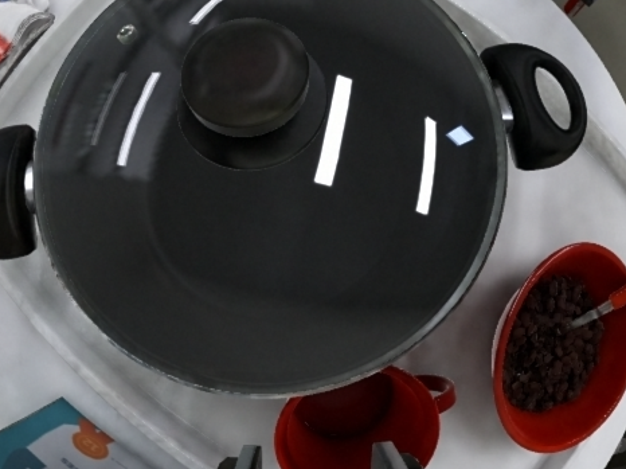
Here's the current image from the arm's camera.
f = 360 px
**i need the depth for the black pot @ (x=508, y=73)
(Unit: cm)**
Approximately 16.9 cm.

**how far left-right is the red bowl @ (x=598, y=282) relative to the hand
(Unit: cm)**
Right 24.6 cm.

**How big is the sideways gap from the hand to the black pot @ (x=508, y=73), and which way? (Unit: cm)**
Right 11.3 cm.

**Homework: in the wrist camera image, how far above or below the gripper axis is the red bowl @ (x=598, y=282)? (Unit: cm)**
Up 5.3 cm.

**Gripper frame: the black pot @ (x=508, y=73)'s up/down offset from the tool axis? (Unit: cm)**
Up 18.1 cm.

